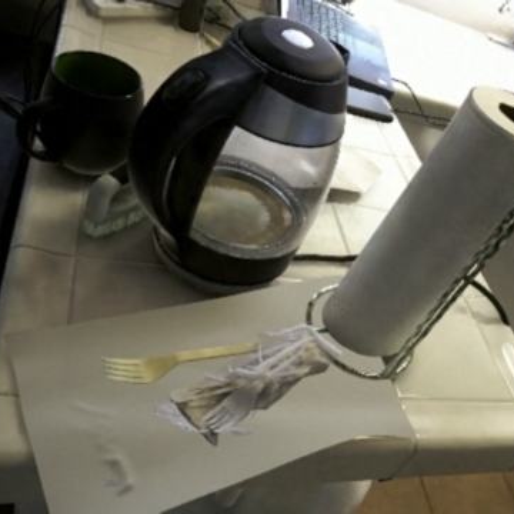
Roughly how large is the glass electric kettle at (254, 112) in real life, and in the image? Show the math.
True span ≈ 24.7 cm
Opposite edges: (178, 265), (300, 22)
Span in the image = sqrt((300 - 178)^2 + (265 - 22)^2) = 272 px
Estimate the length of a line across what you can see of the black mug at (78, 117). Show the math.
True span ≈ 12.5 cm
Opposite edges: (63, 164), (100, 53)
Span in the image = sqrt((100 - 63)^2 + (164 - 53)^2) = 117 px
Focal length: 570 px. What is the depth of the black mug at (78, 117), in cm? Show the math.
Distance from the camera = focal length * true span / span in the image = 570 * 12.5 / 117 = 60.9 cm
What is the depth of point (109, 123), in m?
0.566
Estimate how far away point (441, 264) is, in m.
0.488
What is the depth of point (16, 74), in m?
1.260
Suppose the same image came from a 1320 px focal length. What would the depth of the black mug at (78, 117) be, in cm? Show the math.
Distance from the camera = focal length * true span / span in the image = 1320 * 12.5 / 117 = 141.0 cm
